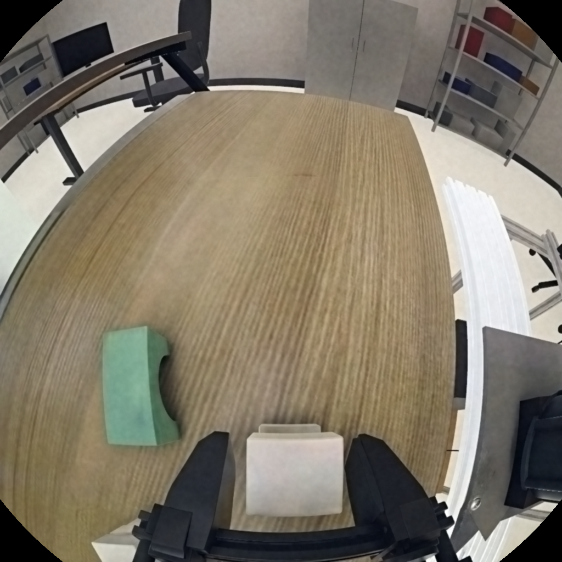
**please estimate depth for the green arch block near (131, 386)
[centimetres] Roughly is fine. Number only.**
10

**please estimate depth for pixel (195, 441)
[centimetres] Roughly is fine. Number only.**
11

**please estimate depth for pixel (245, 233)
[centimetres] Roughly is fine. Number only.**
18

